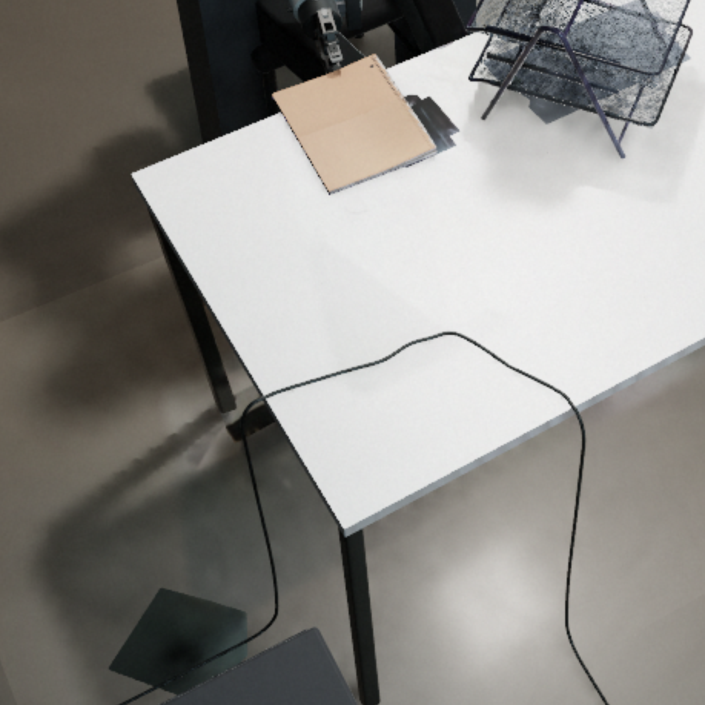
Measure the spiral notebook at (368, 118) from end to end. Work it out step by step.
Actual size ≈ 20.4 cm
Edges: (299, 145), (408, 103)
Size in the image = √((408 - 299)² + (145 - 103)²) = 117 px
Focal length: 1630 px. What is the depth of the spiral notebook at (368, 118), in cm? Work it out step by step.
Depth = focal length · actual size / size in the image = 1630 · 20.4 / 117 = 284.2 cm
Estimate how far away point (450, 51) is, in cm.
300.2
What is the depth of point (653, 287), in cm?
266.7
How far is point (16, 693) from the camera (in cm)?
290.6
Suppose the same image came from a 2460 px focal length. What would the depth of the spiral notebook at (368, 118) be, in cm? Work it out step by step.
Depth = focal length · actual size / size in the image = 2460 · 20.4 / 117 = 428.9 cm
